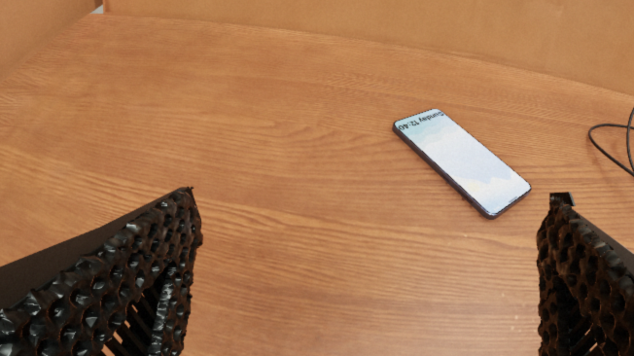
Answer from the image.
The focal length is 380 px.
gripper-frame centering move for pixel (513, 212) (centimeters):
right 13.7, then down 18.2
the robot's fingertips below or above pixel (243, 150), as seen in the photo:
below
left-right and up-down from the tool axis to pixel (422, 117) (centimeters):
right 5.2, then down 14.5
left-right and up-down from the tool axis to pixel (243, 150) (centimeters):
left 13.4, then down 13.5
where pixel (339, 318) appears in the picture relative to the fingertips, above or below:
below
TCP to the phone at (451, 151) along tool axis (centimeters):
26.0
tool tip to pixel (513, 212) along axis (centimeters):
19.1
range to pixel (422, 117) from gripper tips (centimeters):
35.1
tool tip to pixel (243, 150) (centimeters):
29.7
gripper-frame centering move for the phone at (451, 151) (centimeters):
right 8.0, then down 15.5
